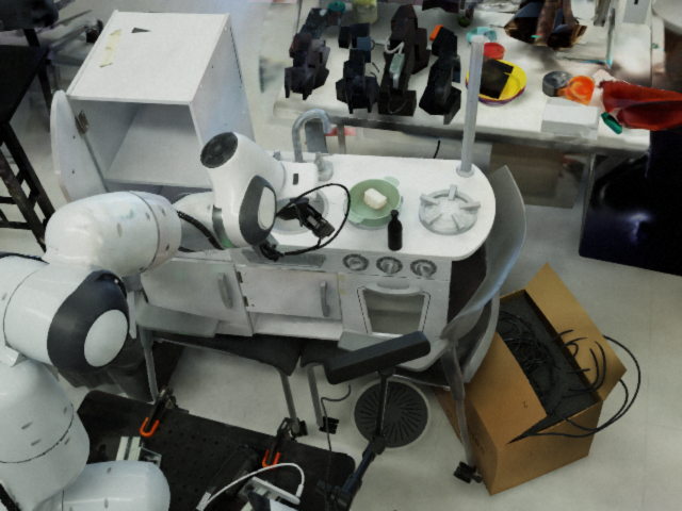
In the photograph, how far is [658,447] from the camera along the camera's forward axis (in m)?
2.272

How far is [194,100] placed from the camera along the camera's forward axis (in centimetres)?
142.9

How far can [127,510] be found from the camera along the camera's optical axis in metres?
1.013

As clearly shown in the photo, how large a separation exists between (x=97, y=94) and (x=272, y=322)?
2.585ft

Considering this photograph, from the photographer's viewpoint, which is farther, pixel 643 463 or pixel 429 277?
pixel 643 463

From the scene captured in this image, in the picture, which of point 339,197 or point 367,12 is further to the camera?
point 367,12

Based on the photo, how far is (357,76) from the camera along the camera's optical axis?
88.77 inches

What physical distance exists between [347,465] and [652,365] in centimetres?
138.0

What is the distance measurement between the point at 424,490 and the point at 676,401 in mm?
839

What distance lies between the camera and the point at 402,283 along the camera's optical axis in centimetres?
172.6

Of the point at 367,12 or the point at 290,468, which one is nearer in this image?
the point at 290,468

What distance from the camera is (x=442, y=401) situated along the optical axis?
2.310 m

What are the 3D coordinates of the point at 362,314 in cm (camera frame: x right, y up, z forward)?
(5.3, -14.3, 184.3)

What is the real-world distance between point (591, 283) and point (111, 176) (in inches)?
68.66

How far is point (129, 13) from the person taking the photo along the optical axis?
1616 millimetres

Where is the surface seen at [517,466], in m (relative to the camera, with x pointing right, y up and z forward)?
(0.483, -0.579, 2.086)

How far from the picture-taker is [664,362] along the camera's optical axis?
2454 mm
